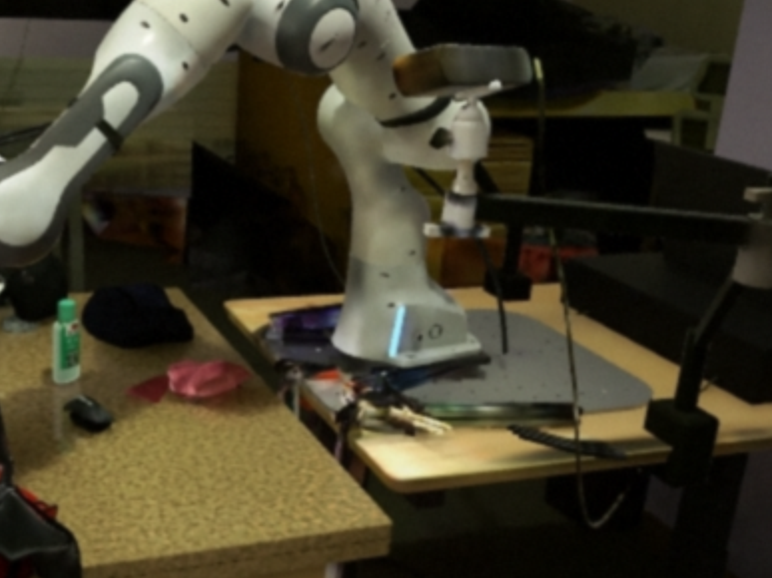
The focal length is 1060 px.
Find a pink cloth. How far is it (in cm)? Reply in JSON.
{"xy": [196, 373], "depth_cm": 145.5}
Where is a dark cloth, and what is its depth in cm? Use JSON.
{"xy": [130, 325], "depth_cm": 161.5}
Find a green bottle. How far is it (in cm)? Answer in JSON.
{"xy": [62, 365], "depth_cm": 146.0}
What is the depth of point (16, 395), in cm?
142.6
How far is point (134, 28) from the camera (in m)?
1.106
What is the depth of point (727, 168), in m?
1.693
